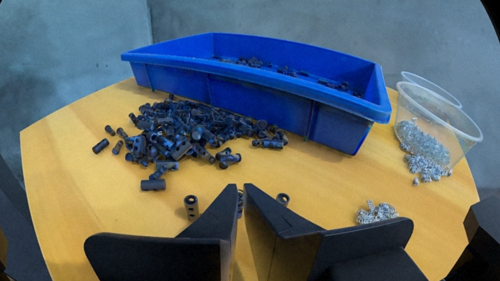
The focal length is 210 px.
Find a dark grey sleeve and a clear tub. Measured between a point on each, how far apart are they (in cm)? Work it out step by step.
Dark grey sleeve: at (154, 184), depth ≈ 15.1 cm
Clear tub: at (428, 114), depth ≈ 13.8 cm
Difference across the image ≈ 26.2 cm
Depth difference = 15.1 − 13.8 = 1.3 cm
Straight-line distance = √(difference across the image² + depth difference²) = √(26.2² + 1.3²) = 26.2 cm
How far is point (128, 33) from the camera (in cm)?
75.2
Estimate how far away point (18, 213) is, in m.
0.257
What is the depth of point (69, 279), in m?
0.095
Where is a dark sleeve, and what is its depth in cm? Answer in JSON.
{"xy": [191, 212], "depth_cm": 12.7}
